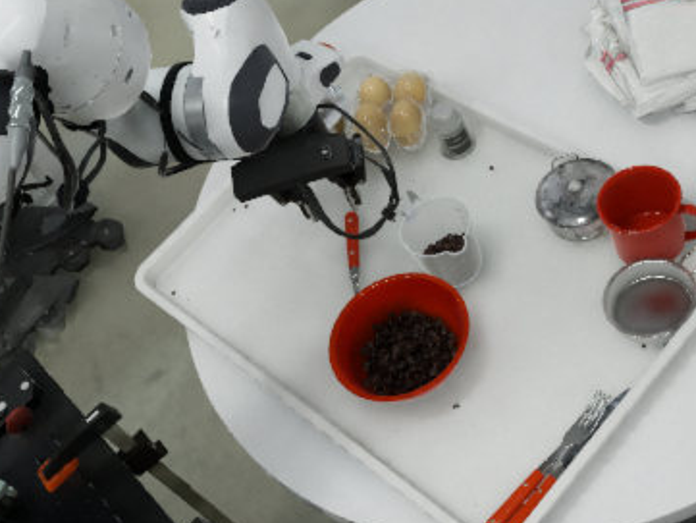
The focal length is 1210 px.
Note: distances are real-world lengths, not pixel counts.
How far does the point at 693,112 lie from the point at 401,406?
19.47 inches

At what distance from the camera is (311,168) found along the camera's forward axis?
4.163ft

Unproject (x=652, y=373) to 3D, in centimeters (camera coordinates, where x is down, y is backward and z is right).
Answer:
(11.4, -122.2, 31.0)

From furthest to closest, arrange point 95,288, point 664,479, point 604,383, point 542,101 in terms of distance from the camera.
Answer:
point 95,288 > point 542,101 > point 604,383 > point 664,479

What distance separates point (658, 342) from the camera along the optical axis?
4.133 ft

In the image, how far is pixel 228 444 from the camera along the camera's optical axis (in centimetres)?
229.4

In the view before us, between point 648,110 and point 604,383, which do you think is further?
point 648,110

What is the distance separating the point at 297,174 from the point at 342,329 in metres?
0.196

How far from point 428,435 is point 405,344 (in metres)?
0.111

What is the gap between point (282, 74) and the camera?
1.245 meters

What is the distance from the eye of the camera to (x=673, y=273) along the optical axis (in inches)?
50.99

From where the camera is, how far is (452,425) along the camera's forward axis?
130.3cm

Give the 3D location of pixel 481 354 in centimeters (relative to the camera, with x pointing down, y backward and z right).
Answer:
(10.3, -134.1, 14.8)

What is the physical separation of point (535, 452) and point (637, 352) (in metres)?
0.153

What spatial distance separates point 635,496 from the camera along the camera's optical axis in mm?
1189

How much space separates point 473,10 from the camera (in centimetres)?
166.2

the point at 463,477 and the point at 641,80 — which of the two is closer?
the point at 463,477
